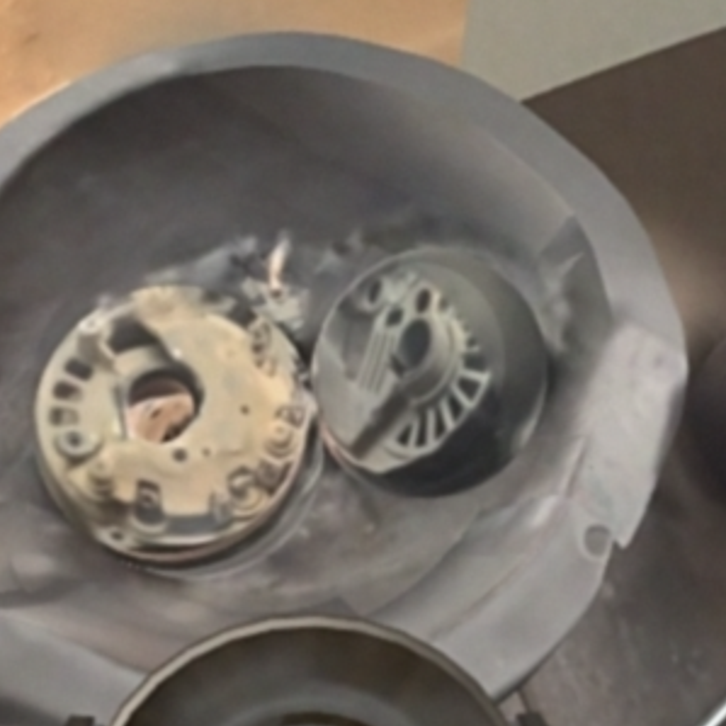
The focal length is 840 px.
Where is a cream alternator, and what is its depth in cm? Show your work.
Location: (197, 474)
Opposite edges: (177, 286), (177, 577)
Span in pixels = 577 − 286 = 291 px
True span ≈ 11.9 cm
Depth = focal length × true span / span in pixels = 840 × 11.9 / 291 = 34.4 cm
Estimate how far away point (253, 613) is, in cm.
38.1
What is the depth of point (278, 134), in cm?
37.7
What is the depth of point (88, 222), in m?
0.391
